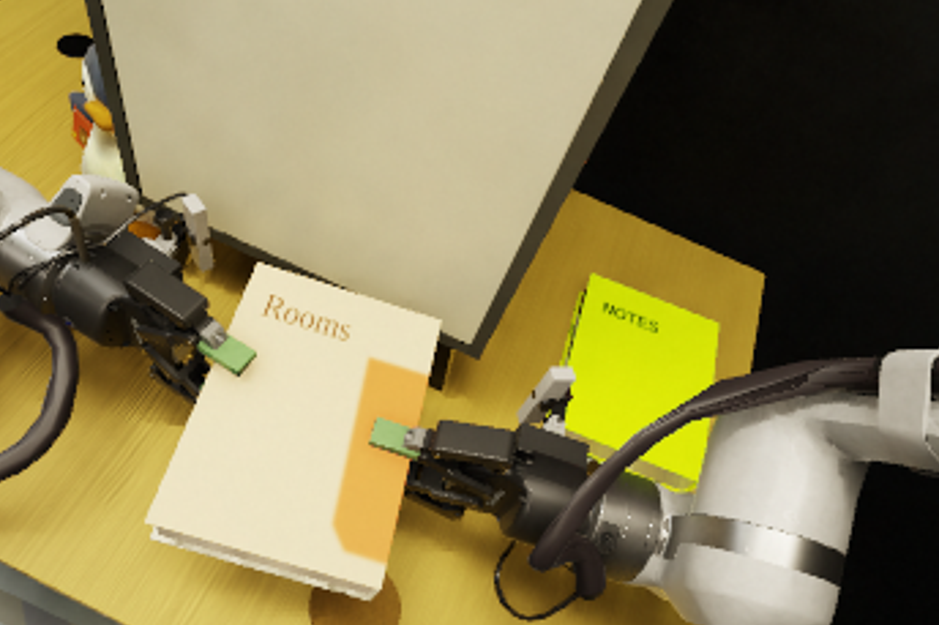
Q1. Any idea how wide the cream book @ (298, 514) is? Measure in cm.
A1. 16.7 centimeters

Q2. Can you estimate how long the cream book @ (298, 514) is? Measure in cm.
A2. 24.0 centimeters

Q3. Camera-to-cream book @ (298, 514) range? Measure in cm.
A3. 46.9 centimeters

